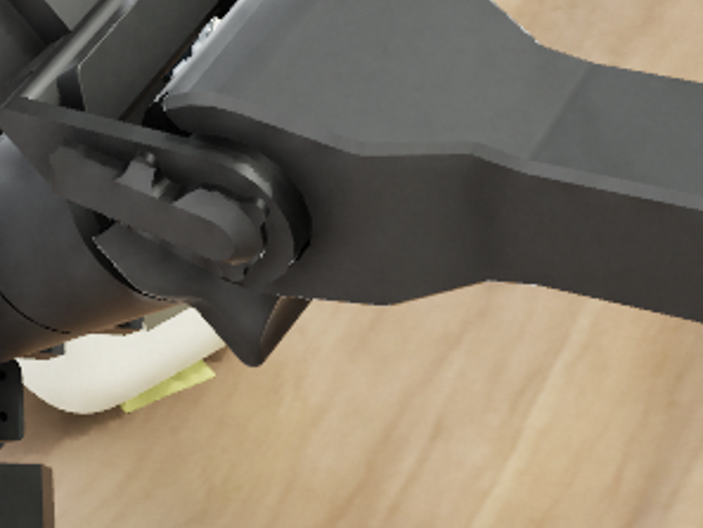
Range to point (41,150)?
51.7 centimeters
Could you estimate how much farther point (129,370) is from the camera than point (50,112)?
46.2 centimeters
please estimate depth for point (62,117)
50.9 centimeters
